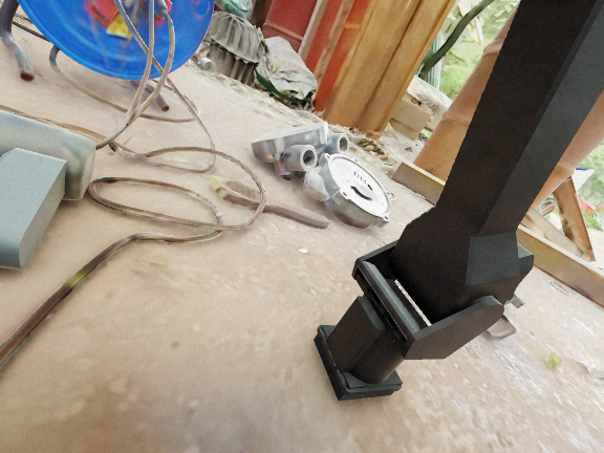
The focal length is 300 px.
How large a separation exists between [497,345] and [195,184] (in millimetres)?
505

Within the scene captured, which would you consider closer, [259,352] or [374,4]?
[259,352]

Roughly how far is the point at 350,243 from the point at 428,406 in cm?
27.0

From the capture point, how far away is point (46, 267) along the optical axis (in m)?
0.230

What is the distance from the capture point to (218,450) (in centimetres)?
18.3

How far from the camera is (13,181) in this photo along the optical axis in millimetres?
224

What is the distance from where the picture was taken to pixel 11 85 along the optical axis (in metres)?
0.447

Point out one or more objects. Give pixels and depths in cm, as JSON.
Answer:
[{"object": "thin cable", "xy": [176, 168], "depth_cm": 45.1}, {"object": "thin brown cord", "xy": [31, 323], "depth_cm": 18.6}, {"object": "metal casing", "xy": [296, 148], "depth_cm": 57.5}]

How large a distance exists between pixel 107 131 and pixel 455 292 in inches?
20.52

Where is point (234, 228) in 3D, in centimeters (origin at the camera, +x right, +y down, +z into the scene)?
(-8.4, 0.2, 36.9)

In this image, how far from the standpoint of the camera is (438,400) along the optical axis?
12.00 inches

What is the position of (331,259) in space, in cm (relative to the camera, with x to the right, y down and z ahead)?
(4.2, 4.9, 44.4)

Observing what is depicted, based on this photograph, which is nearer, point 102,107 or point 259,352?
point 259,352

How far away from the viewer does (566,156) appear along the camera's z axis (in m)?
1.196

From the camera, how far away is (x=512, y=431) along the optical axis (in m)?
0.315

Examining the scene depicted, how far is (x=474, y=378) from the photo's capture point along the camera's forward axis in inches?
14.22

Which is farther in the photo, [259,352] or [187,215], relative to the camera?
[187,215]

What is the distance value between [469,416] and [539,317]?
0.451 metres
